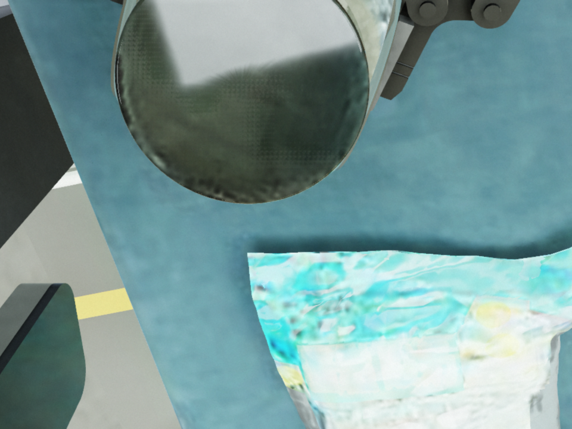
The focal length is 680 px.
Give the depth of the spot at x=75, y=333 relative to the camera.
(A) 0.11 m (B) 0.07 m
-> A
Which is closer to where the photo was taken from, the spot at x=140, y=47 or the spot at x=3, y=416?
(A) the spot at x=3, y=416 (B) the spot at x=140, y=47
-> A
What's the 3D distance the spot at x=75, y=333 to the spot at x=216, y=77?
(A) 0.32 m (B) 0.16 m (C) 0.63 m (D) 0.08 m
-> D
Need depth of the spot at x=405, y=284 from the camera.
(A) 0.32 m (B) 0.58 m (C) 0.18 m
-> A
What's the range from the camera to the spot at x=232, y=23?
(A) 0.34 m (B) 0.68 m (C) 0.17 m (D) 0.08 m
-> C
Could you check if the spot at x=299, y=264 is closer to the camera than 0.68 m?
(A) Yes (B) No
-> A
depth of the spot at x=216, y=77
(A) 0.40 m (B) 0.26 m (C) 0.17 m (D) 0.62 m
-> C
